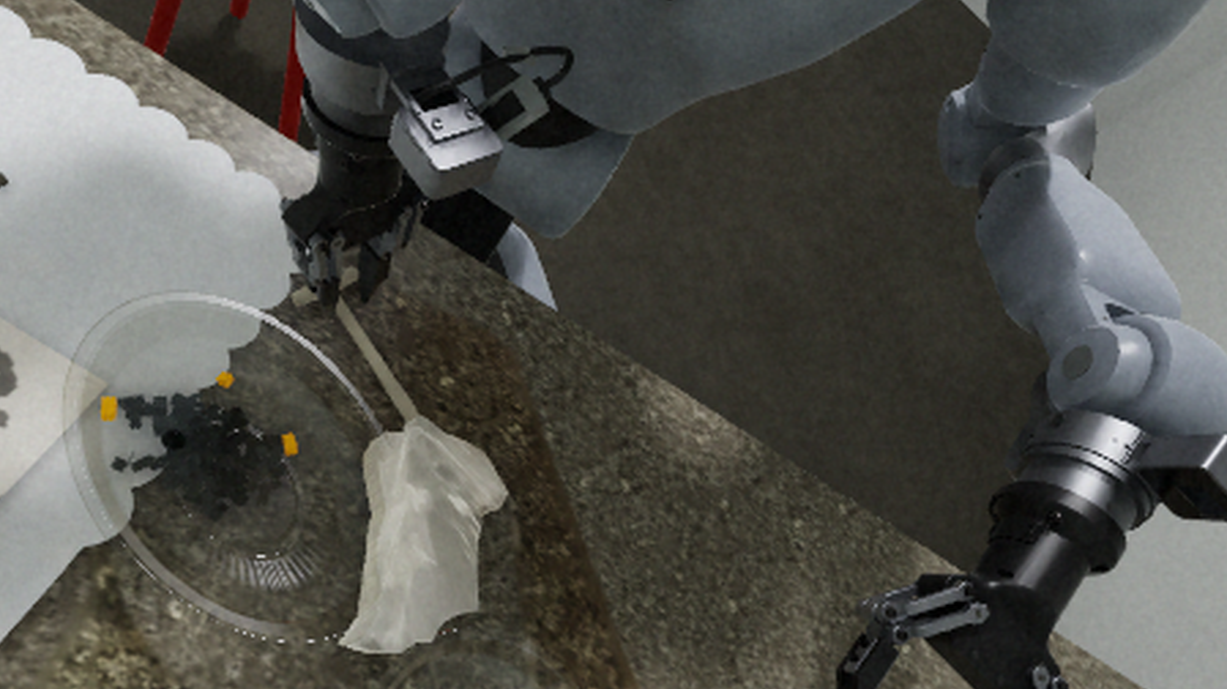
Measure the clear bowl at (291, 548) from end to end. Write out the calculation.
Actual span ≈ 21.0 cm
Edge pixels: (214, 634), (233, 301)
Apparent span = √((233 − 214)² + (634 − 301)²) = 334 px
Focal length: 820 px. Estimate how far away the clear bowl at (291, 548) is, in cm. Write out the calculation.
Distance from the camera = focal length × actual span / apparent span = 820 × 21.0 / 334 = 51.6 cm
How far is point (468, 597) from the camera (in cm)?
52.9
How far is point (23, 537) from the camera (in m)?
0.489
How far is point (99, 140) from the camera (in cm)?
57.7
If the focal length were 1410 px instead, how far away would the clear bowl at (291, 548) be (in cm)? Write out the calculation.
Distance from the camera = focal length × actual span / apparent span = 1410 × 21.0 / 334 = 88.7 cm
